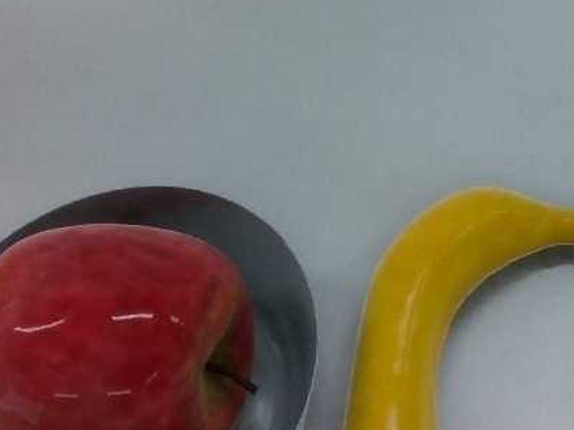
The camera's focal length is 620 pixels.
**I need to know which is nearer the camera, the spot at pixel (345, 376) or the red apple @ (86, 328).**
the red apple @ (86, 328)

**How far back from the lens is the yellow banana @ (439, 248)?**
~20 cm

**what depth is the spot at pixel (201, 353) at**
~17 cm

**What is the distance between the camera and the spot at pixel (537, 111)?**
~28 cm

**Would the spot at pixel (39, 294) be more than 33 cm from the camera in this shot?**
no

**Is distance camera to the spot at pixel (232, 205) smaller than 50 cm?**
yes

